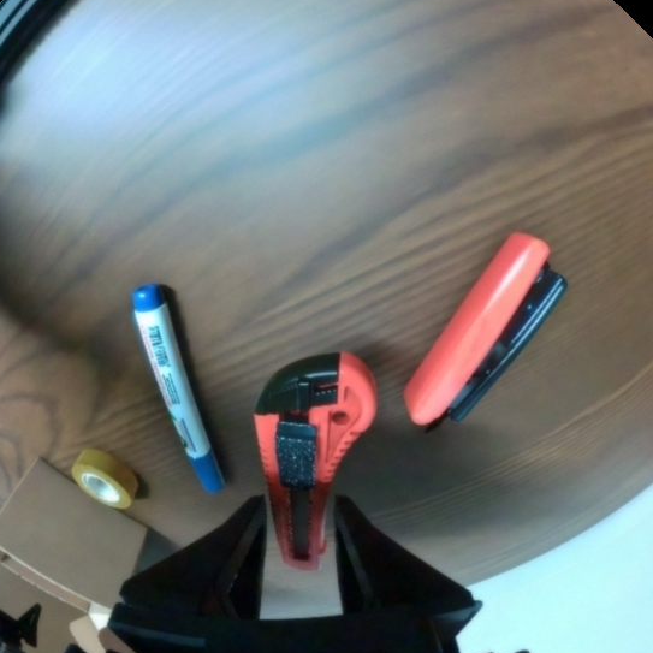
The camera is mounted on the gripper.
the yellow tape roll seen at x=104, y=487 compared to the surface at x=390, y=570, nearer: the surface at x=390, y=570
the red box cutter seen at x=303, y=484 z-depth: 105 mm
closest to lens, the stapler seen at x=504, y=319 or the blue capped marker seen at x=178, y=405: the stapler
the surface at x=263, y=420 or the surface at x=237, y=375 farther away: the surface at x=237, y=375
